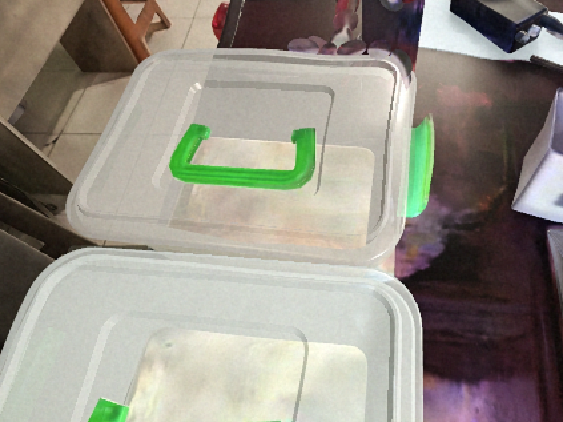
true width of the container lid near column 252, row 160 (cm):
23.6
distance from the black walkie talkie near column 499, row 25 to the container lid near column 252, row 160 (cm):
38.6
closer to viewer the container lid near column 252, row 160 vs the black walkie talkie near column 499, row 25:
container lid
